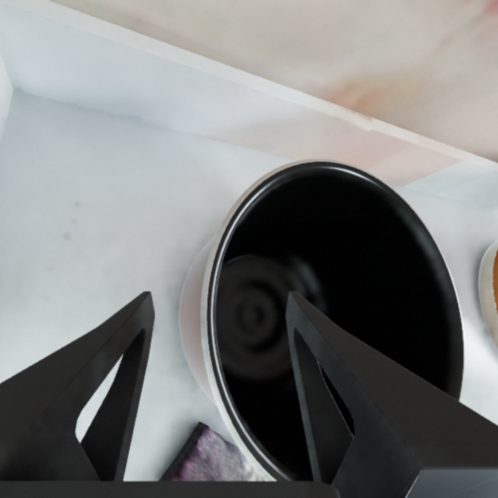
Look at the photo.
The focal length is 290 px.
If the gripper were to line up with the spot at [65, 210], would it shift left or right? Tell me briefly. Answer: That's left.
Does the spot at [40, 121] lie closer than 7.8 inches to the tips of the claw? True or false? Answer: False.
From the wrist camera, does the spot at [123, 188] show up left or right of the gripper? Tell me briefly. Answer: From what I can see, left.
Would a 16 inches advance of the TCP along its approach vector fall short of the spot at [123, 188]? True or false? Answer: False.
